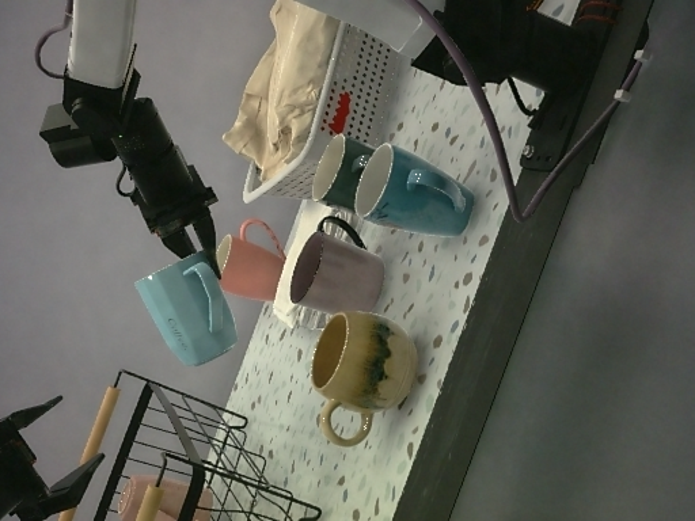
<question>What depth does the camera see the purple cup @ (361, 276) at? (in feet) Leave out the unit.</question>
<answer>4.3</answer>
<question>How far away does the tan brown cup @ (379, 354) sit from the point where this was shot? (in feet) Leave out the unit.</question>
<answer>3.6</answer>
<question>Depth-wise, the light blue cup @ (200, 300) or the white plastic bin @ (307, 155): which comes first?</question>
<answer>light blue cup</answer>
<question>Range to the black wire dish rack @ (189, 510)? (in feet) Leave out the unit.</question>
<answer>3.9</answer>
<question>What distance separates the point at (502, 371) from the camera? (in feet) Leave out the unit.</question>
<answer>3.2</answer>
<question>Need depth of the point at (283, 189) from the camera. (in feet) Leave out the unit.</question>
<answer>5.2</answer>
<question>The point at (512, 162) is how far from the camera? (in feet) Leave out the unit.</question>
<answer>3.7</answer>
